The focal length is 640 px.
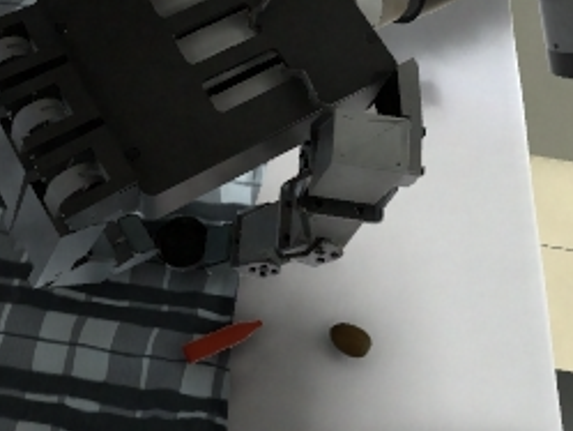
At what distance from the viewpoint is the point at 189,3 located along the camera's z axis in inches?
10.83

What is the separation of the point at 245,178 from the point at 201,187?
0.143 meters

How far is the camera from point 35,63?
0.788 ft

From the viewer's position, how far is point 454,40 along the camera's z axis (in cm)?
51.4

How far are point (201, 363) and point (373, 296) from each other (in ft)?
0.380

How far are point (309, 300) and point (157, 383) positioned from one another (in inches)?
4.10

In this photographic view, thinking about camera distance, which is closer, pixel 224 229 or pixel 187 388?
pixel 187 388

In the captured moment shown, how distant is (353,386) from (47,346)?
0.172 metres

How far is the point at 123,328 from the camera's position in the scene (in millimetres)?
345

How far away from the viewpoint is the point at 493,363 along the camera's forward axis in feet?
1.285

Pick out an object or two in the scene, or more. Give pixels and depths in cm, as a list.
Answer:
- black cap (178, 243): 38.0 cm

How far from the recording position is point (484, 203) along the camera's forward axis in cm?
44.5

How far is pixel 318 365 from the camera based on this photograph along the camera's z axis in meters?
0.369

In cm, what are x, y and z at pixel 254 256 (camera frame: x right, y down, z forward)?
(-1.8, 2.2, 33.9)

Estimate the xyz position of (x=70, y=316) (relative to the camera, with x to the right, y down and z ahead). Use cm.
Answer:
(-12.1, 5.7, 34.3)

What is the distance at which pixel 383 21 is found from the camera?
301 mm
